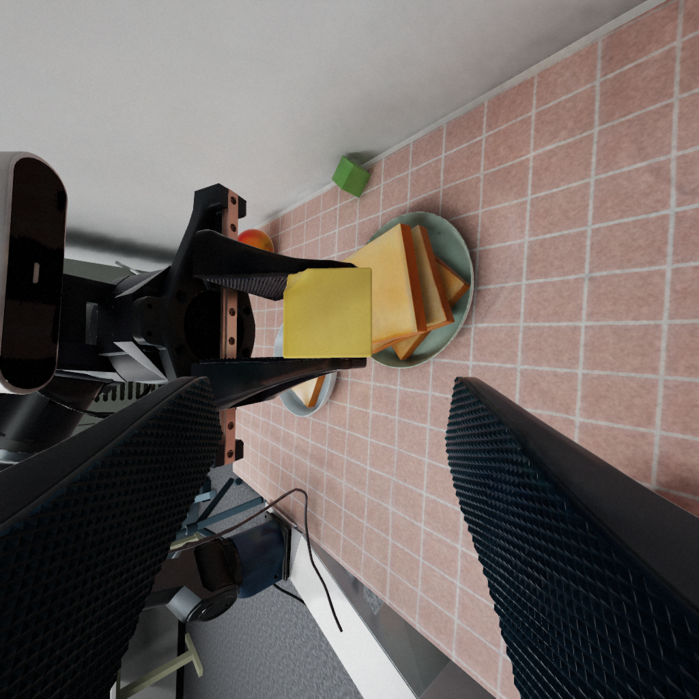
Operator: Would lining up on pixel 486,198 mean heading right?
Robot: yes
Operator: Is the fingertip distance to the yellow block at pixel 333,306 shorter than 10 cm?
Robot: yes
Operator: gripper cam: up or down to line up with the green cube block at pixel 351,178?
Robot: up
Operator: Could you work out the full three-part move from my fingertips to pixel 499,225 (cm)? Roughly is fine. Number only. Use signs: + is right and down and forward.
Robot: 15, -2, 26
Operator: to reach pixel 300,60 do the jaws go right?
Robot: no
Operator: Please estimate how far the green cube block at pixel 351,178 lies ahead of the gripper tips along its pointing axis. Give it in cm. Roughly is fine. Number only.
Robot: 43
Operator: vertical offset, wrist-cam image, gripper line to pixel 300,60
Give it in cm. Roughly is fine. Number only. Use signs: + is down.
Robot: -15
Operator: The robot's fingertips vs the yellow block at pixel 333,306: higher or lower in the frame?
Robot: lower
